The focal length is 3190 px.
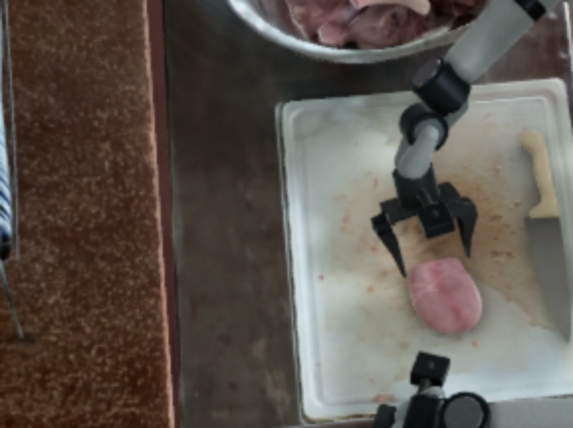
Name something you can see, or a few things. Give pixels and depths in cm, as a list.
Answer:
- raw pink meat (437,280): 432.8 cm

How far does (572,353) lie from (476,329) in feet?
0.437

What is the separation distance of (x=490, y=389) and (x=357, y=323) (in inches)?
8.09

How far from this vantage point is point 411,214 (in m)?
4.287

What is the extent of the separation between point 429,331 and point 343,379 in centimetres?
13.5

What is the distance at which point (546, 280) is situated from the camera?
14.244 ft

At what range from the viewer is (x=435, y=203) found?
13.921 feet

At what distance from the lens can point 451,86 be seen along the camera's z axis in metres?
4.242

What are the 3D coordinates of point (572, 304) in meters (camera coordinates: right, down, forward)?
(0.388, 0.123, 4.333)

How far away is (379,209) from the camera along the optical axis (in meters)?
4.428

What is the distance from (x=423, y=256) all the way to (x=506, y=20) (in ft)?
1.190

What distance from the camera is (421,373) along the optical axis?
3.950 metres

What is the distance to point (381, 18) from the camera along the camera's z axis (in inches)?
177.60

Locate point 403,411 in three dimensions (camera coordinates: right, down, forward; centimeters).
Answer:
(14.2, 24.0, 388.0)

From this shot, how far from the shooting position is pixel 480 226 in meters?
4.404
